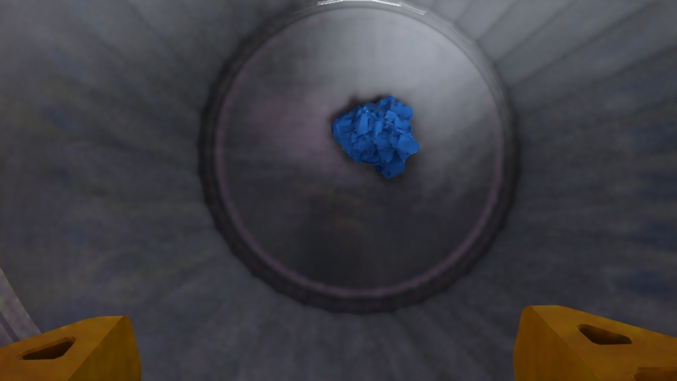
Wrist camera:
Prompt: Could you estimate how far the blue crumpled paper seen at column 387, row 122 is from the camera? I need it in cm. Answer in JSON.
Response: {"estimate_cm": 34.8}

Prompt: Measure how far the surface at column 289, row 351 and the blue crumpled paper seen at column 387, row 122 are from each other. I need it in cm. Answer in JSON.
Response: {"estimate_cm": 14.5}

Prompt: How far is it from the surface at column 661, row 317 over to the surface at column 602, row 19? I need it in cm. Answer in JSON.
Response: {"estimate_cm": 13.2}

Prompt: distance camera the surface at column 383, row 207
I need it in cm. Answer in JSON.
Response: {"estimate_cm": 37.7}

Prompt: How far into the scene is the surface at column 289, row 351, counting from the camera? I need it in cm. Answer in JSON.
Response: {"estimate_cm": 26.1}

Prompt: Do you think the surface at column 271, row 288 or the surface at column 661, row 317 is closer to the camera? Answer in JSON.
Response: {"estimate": "surface at column 661, row 317"}

